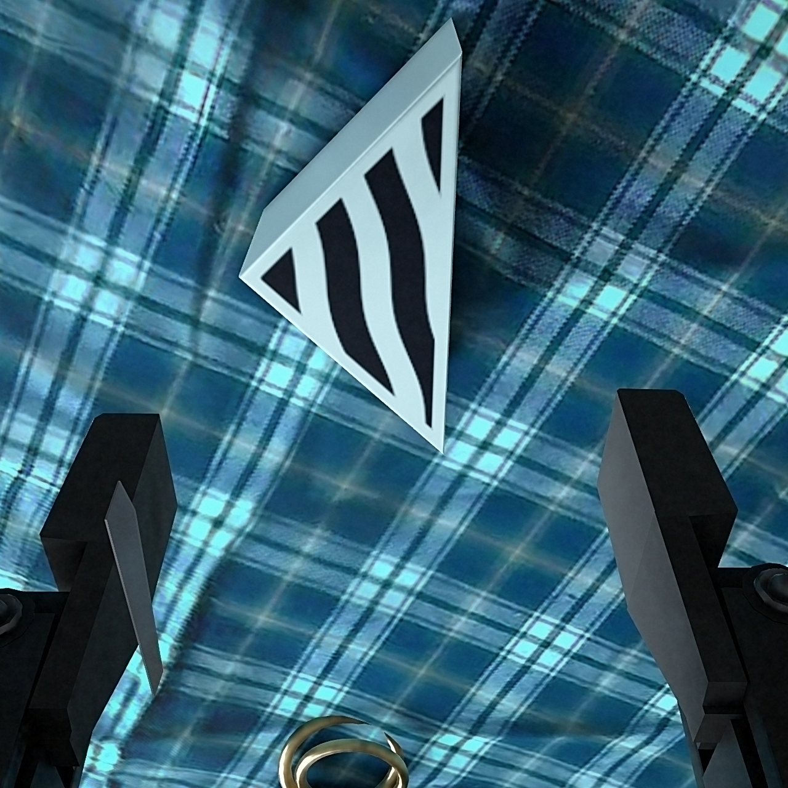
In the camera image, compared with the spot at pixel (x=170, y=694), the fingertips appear higher.
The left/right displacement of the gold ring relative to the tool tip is 2.1cm left.
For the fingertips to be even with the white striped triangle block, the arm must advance 2.9cm.
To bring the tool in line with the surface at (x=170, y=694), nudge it left.
